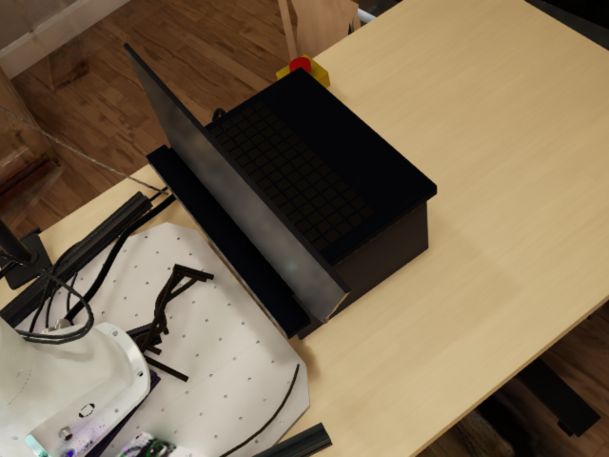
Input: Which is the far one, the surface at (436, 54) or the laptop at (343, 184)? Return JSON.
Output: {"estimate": "surface at (436, 54)"}
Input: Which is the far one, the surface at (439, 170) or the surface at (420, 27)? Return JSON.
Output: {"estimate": "surface at (420, 27)"}
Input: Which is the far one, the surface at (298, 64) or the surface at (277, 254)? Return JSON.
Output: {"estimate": "surface at (298, 64)"}
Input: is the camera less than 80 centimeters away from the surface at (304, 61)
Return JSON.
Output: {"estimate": false}
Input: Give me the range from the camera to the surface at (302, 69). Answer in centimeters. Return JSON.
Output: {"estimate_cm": 111.3}
